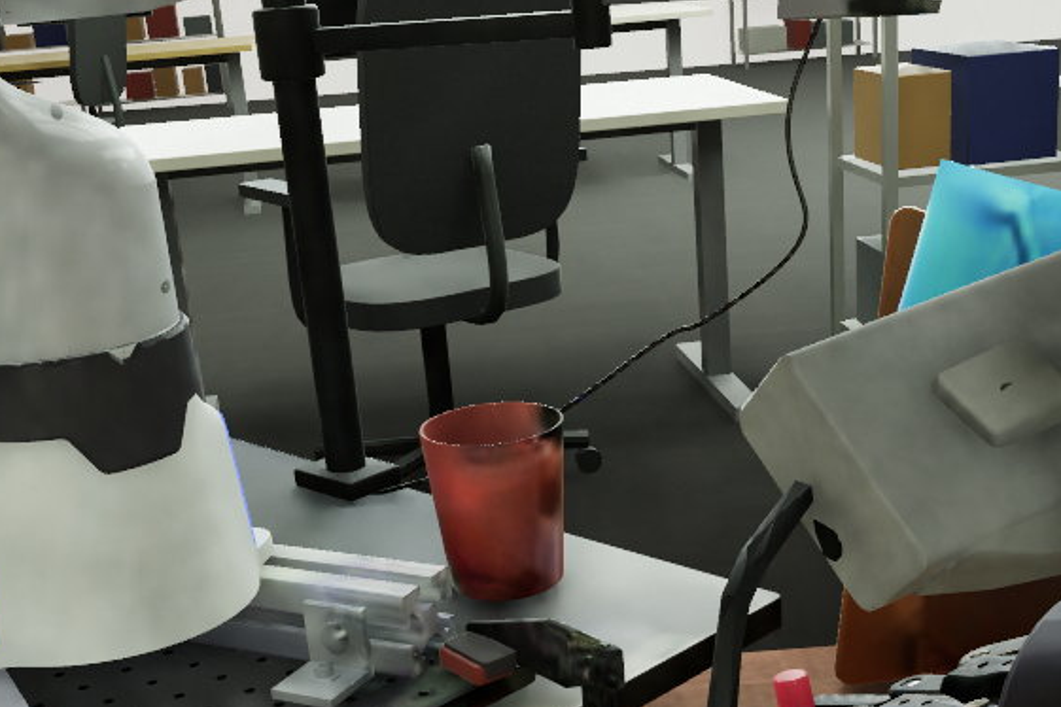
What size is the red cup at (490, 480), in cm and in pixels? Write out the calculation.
Real size ≈ 12.1 cm
Opposite edges: (490, 402), (490, 601)
Apparent size = 601 - 402 = 199 px
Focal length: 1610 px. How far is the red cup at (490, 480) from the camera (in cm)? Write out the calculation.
Distance = focal length * real size / apparent size = 1610 * 12.1 / 199 = 97.9 cm
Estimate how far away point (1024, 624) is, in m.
2.301
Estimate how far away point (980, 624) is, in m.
2.328
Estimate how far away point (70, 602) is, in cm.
74.0
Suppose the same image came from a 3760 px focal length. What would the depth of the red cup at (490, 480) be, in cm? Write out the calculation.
Distance = focal length * real size / apparent size = 3760 * 12.1 / 199 = 228.6 cm
